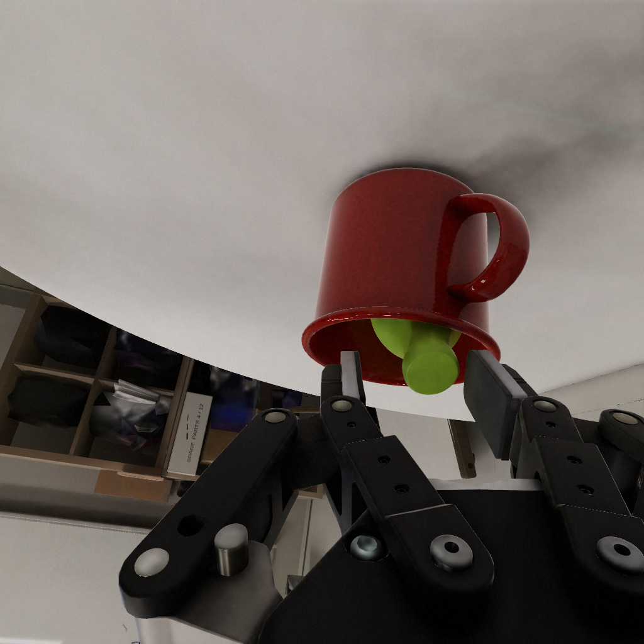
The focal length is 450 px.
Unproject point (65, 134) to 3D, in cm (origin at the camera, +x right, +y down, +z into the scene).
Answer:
(-12.9, -9.4, 22.6)

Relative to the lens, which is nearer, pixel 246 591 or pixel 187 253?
pixel 246 591

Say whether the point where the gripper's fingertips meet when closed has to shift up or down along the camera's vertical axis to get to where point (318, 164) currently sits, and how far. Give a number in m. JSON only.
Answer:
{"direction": "up", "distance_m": 0.098}

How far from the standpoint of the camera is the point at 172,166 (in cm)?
23.7

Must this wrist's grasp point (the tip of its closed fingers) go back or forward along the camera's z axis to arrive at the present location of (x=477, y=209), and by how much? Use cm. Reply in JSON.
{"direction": "forward", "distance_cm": 2.1}

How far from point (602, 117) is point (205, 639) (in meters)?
0.211

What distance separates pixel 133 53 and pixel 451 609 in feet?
0.688

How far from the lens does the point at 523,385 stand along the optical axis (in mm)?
144

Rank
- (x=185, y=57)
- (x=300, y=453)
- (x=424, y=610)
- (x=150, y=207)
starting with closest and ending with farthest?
(x=424, y=610) → (x=300, y=453) → (x=185, y=57) → (x=150, y=207)

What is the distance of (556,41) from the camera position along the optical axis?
0.153 meters

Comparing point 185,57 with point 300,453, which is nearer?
point 300,453

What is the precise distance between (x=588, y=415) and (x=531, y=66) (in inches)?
14.14

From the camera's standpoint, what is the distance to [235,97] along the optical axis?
0.191 meters

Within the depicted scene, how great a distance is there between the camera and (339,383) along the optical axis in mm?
149

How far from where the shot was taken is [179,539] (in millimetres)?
81

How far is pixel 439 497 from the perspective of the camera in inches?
3.28

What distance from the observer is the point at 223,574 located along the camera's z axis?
0.080 m

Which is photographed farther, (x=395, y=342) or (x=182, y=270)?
(x=182, y=270)

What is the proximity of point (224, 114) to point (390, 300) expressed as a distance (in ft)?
0.367

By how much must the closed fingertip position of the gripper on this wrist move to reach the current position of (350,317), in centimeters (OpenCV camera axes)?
(-2.2, -2.2, 0.8)

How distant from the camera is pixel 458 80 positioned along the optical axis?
6.71 inches

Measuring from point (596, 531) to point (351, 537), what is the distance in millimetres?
42

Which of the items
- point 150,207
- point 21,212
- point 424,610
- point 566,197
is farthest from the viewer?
point 21,212

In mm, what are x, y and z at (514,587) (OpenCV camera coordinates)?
(31, 43, 73)

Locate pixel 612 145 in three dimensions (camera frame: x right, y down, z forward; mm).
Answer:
(122, -74, 187)

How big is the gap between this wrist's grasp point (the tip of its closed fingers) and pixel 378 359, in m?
0.085

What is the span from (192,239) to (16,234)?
0.139 meters
